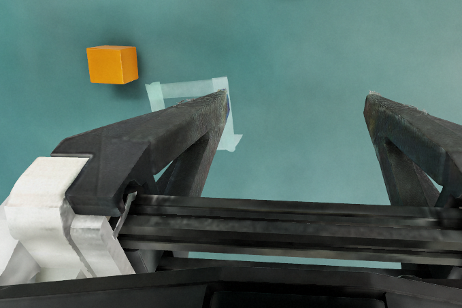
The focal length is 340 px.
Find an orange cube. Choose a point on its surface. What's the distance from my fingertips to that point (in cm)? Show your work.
Where the fingertips would meet: at (296, 104), depth ≈ 16.2 cm
Orange cube: at (112, 58), depth ≈ 24.1 cm
Ahead = object depth − fingertip depth = 24.1 − 16.2 = 7.9 cm
Right of the fingertips ≈ -12.5 cm
Down from the fingertips ≈ -3.8 cm
Total distance = √(ahead² + right² + down²) = √(7.9² + (-12.5)² + (-3.8)²) = 15.3 cm
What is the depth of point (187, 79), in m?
0.269
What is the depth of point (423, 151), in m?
0.102
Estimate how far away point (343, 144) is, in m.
0.278
